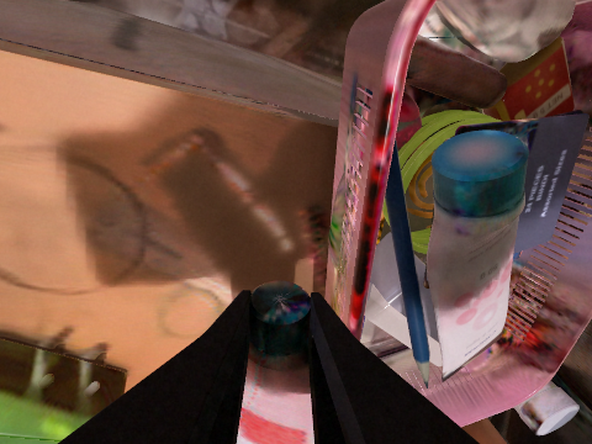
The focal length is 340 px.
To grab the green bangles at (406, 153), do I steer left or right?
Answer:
That's right.
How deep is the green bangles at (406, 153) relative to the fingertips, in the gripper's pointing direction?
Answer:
5.2 cm in the pointing direction.
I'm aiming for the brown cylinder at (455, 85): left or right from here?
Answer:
Right, judging by the image.
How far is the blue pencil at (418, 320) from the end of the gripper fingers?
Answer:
Around 7.0 cm to the blue pencil at (418, 320).
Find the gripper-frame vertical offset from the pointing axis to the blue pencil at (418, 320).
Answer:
It's 2.8 cm down.
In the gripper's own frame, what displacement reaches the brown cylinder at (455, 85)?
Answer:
The gripper should go 6.9 cm right, 6.5 cm up and 5.6 cm forward.
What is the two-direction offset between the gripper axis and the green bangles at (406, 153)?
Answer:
To line the gripper up with the green bangles at (406, 153) in its own frame, it should move 5.3 cm right and 3.8 cm up.
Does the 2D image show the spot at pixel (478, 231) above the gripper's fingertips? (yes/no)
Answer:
Yes.
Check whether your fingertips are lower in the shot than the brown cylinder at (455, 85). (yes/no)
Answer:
Yes.
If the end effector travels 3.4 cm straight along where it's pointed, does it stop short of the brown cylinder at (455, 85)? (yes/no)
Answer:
yes
